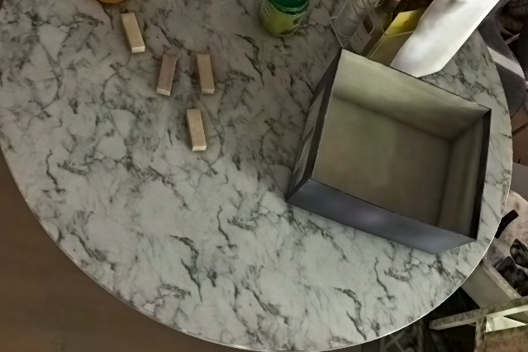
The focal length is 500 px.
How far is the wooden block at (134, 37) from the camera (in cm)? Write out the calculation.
Real span ≈ 7.7 cm
Opposite edges: (126, 13), (139, 52)
Apparent span = √((139 - 126)² + (52 - 13)²) = 41 px
Distance from the camera = focal length · real span / apparent span = 500 · 7.7 / 41 = 93.9 cm
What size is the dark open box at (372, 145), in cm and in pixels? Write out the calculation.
Real span ≈ 33.0 cm
Opposite edges: (305, 123), (484, 183)
Apparent span = √((484 - 305)² + (183 - 123)²) = 189 px
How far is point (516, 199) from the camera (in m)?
1.72
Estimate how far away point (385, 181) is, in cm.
96.0
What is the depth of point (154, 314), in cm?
79.7
